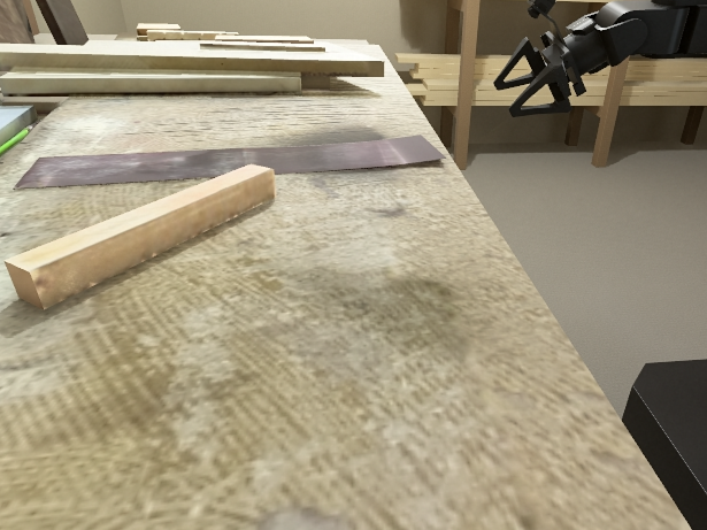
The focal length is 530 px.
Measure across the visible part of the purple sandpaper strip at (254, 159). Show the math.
Physical size ≈ 40.6 cm
Opposite edges: (25, 173), (437, 149)
Apparent size = √((437 − 25)² + (173 − 149)²) = 413 px
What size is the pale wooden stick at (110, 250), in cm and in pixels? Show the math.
Physical size ≈ 20.3 cm
Opposite edges: (15, 288), (275, 186)
Apparent size = √((275 − 15)² + (288 − 186)²) = 279 px
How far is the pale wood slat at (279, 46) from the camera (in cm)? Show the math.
Physical size ≈ 19.6 cm
Opposite edges: (200, 45), (325, 47)
Apparent size = √((325 − 200)² + (47 − 45)²) = 125 px
Distance from the camera = focal length × physical size / apparent size = 530 × 19.6 / 125 = 83.1 cm
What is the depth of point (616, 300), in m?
1.75
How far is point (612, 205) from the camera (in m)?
2.46
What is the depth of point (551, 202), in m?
2.45
